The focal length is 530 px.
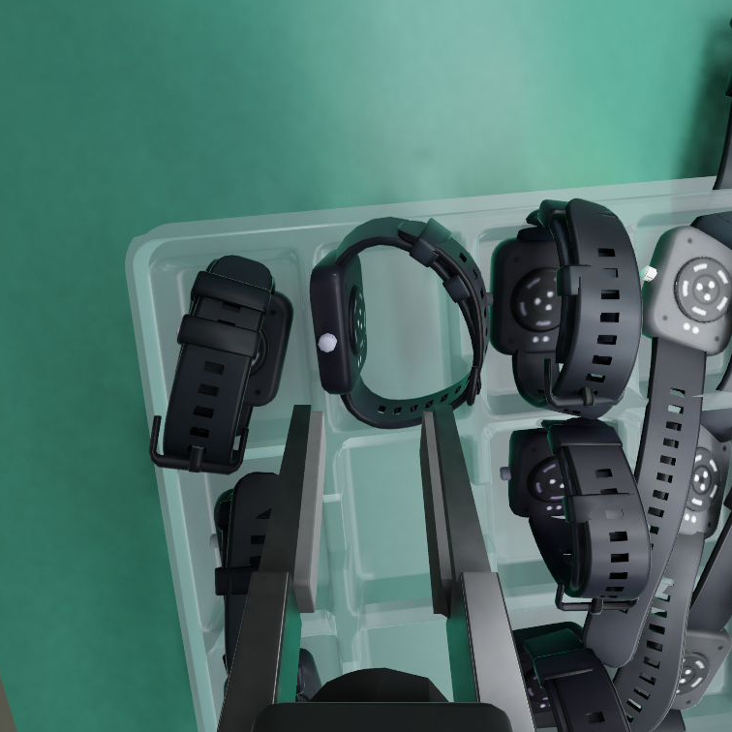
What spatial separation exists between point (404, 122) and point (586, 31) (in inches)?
2.97

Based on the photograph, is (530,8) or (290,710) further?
(530,8)

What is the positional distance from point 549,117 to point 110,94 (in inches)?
6.38

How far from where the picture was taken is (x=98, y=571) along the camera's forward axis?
0.22 meters

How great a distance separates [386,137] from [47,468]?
185 millimetres

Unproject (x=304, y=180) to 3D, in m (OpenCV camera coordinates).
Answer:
(-0.023, -0.070, 0.198)

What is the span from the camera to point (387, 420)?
187 millimetres

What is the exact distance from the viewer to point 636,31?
196 millimetres

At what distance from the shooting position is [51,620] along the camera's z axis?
0.22 m

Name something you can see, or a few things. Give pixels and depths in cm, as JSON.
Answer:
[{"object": "buckled watch", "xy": [454, 269], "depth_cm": 15.4}]

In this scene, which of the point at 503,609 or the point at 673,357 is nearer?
the point at 503,609

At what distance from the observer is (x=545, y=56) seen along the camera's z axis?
0.20 metres

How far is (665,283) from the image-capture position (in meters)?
0.20

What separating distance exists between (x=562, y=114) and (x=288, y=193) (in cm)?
10.8

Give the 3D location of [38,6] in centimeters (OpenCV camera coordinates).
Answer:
(-11.5, -12.6, 18.4)

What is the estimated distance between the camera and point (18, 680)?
22.2 centimetres

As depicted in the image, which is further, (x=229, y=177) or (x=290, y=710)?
(x=229, y=177)

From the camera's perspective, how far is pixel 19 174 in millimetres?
192
